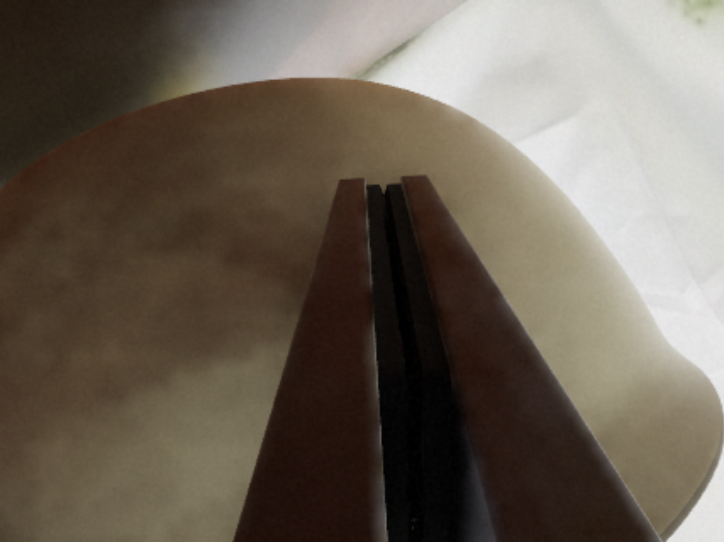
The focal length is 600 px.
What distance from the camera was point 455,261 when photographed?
0.058 metres

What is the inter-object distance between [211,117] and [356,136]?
3.3 cm

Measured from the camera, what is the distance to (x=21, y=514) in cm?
9.3

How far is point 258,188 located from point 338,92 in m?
0.044

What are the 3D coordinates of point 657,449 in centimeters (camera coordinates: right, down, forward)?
(5.2, 3.1, 10.7)

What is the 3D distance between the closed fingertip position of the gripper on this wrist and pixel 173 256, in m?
0.037

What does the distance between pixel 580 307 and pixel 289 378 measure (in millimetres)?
90

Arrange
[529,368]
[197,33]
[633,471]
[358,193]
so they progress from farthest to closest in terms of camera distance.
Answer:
[197,33], [633,471], [358,193], [529,368]

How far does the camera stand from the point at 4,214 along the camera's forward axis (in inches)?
4.97

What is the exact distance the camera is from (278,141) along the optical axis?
4.65 inches

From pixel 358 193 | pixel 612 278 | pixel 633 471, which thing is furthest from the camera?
pixel 612 278

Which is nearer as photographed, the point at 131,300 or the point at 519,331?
the point at 519,331

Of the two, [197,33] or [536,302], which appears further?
[197,33]

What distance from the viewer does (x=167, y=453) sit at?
89mm

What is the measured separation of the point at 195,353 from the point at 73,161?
2.46 inches

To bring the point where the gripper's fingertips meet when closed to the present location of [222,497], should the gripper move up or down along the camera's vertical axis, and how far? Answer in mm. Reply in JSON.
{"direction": "down", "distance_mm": 37}

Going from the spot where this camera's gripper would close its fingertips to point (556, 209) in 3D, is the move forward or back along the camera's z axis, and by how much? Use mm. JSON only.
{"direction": "forward", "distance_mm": 41}

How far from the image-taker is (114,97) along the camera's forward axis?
163 millimetres

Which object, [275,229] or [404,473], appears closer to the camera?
[404,473]

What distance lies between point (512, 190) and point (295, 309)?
57mm

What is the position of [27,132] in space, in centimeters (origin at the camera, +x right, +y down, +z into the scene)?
(-8.4, -3.5, 14.7)

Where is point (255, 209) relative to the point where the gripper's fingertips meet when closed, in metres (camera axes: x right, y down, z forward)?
(-0.023, -0.008, 0.013)

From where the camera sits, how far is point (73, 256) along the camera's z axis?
4.17 inches

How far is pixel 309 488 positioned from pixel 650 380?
4.31 inches

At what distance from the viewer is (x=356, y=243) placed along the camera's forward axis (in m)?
0.064

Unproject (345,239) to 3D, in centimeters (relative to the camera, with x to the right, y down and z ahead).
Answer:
(-0.2, -0.3, 6.5)

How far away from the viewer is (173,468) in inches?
3.49
